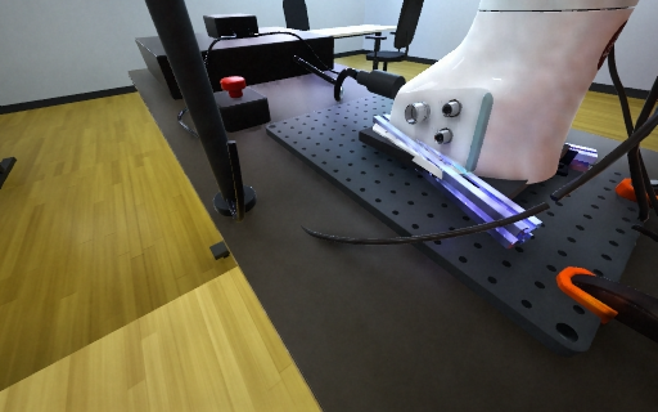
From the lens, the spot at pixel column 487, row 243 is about 0.224 m away.
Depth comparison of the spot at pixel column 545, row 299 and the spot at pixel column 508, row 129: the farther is the spot at pixel column 508, row 129.
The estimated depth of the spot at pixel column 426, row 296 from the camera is 0.199 m.
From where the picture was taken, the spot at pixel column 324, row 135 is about 0.394 m away.
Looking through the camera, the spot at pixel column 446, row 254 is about 0.216 m away.
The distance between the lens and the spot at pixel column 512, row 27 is 0.196 m.
